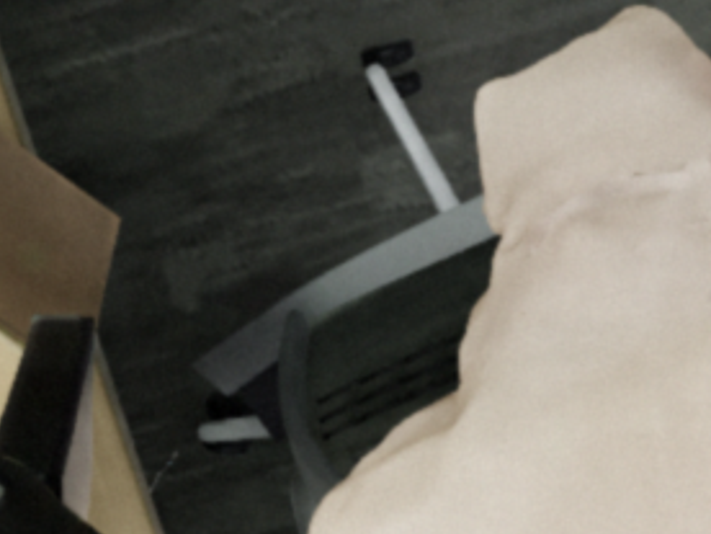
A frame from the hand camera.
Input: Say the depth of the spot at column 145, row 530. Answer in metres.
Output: 0.725 metres.
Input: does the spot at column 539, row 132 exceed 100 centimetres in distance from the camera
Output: No.
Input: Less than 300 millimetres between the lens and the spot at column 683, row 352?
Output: No.
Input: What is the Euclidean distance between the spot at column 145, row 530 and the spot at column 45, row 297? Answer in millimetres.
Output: 270 millimetres.
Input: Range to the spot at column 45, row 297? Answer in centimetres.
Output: 48.7 centimetres.
